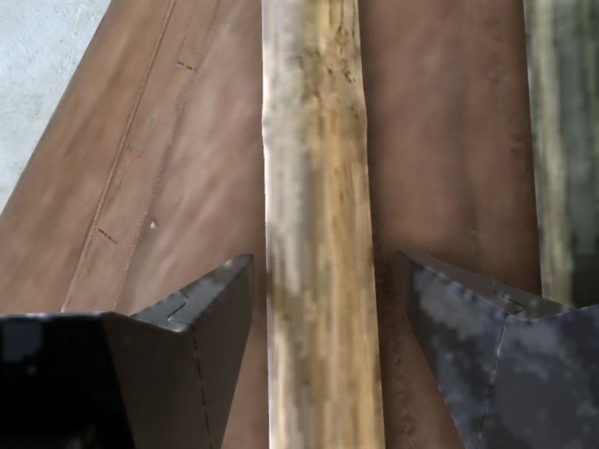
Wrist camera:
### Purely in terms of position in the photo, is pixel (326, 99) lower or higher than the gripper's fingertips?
Pixel (326, 99) is higher in the photo.

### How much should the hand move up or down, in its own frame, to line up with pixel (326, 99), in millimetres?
The gripper should go 51 millimetres up.

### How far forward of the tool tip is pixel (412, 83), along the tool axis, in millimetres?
Something like 34 millimetres.

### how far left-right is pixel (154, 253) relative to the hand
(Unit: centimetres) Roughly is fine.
Should be 7 centimetres left.

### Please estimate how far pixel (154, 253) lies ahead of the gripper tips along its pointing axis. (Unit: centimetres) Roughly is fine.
4 centimetres.

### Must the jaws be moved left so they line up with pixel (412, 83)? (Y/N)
N

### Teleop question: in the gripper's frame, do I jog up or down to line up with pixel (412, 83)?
You'd move up.

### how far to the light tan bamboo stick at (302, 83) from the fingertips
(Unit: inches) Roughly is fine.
It's 2 inches.

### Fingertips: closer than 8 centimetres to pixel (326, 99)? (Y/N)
Y

